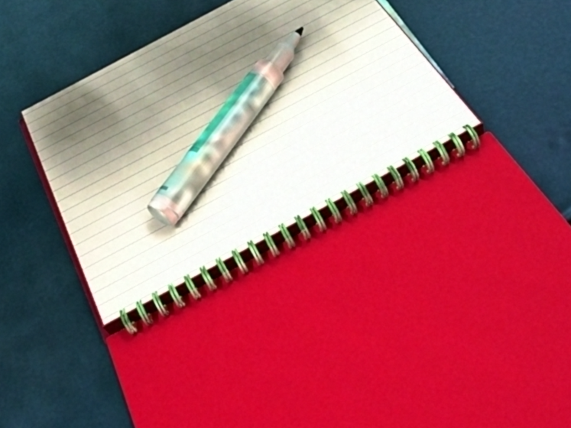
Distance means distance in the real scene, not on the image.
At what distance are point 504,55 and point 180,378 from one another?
0.762ft

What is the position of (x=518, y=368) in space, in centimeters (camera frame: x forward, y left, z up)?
(35.7, -9.4, -6.3)

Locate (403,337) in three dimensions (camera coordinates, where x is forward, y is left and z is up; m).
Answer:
(0.379, -0.051, -0.053)

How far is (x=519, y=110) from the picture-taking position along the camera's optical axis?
0.436 metres

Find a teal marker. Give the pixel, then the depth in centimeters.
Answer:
[165,212], 42.5 centimeters

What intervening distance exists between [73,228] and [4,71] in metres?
0.152

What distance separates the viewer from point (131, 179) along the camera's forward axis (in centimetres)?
45.9

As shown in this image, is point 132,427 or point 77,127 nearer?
point 132,427

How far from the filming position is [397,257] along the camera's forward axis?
0.402 m

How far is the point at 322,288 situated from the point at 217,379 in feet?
0.203

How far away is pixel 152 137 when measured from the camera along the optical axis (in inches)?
18.56

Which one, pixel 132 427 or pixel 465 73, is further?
pixel 465 73

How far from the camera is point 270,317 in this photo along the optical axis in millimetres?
402

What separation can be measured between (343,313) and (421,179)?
0.257 ft

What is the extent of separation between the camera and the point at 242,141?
1.490 ft

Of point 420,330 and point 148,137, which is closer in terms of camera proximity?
point 420,330

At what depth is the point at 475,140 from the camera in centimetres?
42.8

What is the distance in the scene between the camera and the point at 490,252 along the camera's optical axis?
39.1cm
